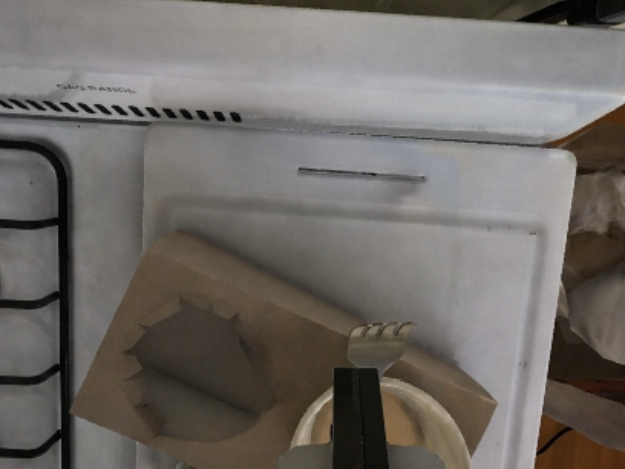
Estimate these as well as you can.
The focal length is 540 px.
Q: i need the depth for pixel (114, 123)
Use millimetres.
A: 398 millimetres
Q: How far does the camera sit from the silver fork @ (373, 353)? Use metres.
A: 0.253 metres
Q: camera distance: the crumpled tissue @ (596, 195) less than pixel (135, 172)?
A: no
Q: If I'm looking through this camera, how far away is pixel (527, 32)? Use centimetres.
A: 28.1 centimetres
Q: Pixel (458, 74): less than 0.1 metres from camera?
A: no
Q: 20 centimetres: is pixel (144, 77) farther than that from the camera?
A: yes
